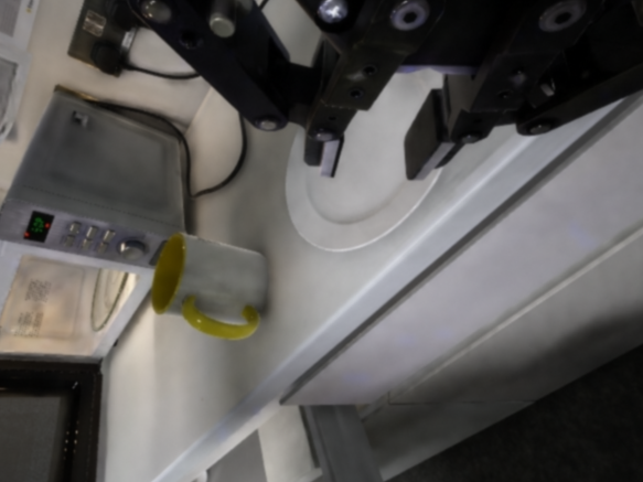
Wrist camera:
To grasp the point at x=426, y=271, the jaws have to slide right.
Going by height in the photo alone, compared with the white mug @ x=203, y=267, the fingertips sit higher.
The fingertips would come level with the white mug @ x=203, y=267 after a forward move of 19.1 centimetres.
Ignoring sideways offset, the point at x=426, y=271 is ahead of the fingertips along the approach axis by 17.0 centimetres.
